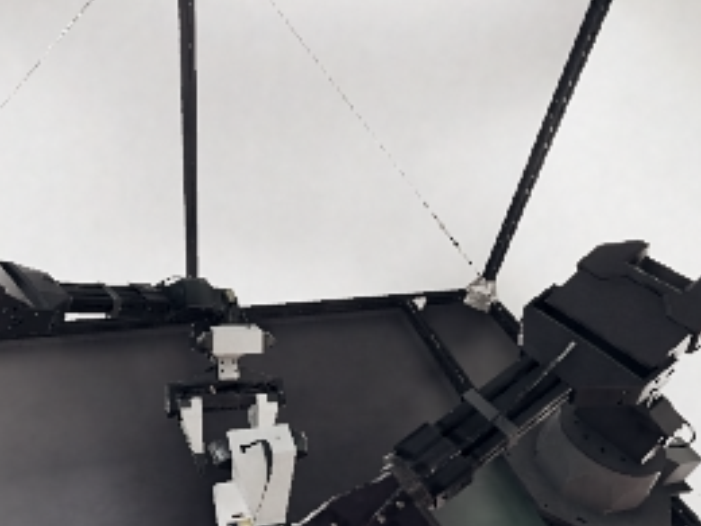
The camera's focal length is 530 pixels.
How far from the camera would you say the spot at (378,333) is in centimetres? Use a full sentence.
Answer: The distance from the camera to the spot at (378,333) is 97.2cm.
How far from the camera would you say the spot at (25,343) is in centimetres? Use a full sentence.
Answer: The distance from the camera to the spot at (25,343) is 78.6cm.
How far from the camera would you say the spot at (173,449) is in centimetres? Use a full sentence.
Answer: The distance from the camera to the spot at (173,449) is 67.8cm.
